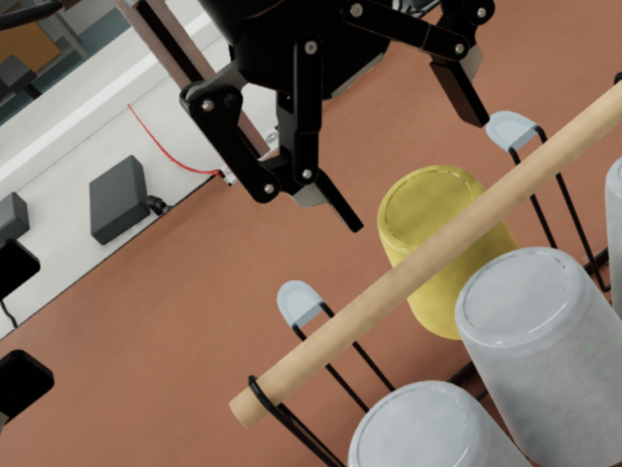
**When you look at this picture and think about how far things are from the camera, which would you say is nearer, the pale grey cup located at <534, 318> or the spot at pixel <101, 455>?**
pale grey cup located at <534, 318>

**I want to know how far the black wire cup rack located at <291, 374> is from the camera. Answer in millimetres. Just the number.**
306

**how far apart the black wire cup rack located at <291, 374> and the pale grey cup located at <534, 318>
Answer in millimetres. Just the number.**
105

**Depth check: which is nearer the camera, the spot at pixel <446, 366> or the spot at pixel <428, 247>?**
spot at pixel <428, 247>

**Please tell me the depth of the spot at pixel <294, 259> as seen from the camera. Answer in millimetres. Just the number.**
652

